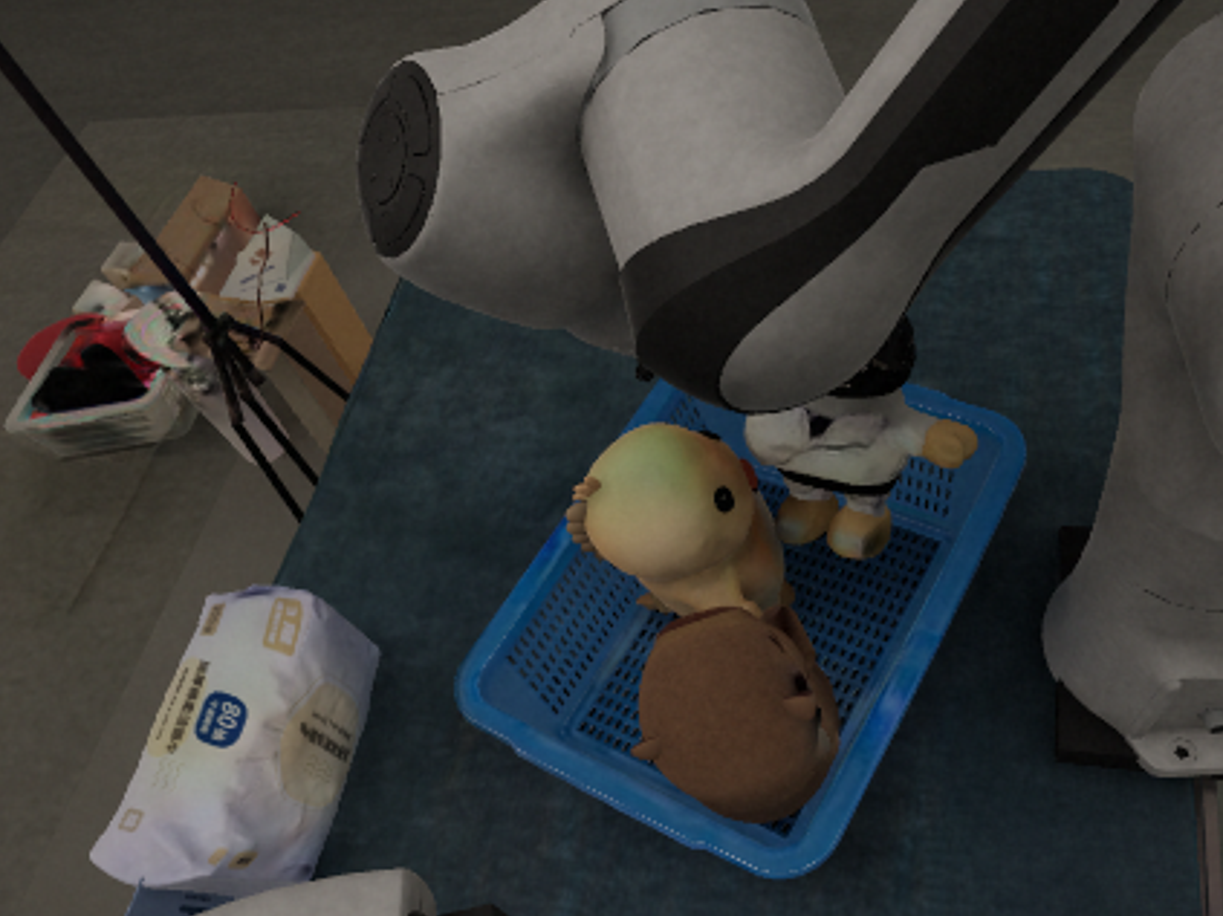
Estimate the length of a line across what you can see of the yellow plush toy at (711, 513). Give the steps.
True size ≈ 10.2 cm
Edge pixels: (644, 584), (754, 469)
Size in pixels = √((754 − 644)² + (584 − 469)²) = 159 px
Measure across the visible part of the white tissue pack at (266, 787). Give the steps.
True size ≈ 12.8 cm
Edge pixels: (150, 735), (332, 817)
Size in pixels = √((332 − 150)² + (817 − 735)²) = 200 px
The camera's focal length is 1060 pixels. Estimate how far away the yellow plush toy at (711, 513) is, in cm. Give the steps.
Distance from the camera = focal length × true size ÷ size in pixels = 1060 × 10.2 ÷ 159 = 68.0 cm
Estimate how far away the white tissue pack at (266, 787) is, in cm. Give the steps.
Distance from the camera = focal length × true size ÷ size in pixels = 1060 × 12.8 ÷ 200 = 67.8 cm
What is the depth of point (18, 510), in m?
2.071
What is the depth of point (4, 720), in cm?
180.1
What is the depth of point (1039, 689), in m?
0.717
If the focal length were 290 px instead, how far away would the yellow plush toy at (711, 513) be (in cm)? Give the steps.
Distance from the camera = focal length × true size ÷ size in pixels = 290 × 10.2 ÷ 159 = 18.6 cm
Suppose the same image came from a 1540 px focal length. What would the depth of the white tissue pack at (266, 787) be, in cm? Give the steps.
Distance from the camera = focal length × true size ÷ size in pixels = 1540 × 12.8 ÷ 200 = 98.6 cm
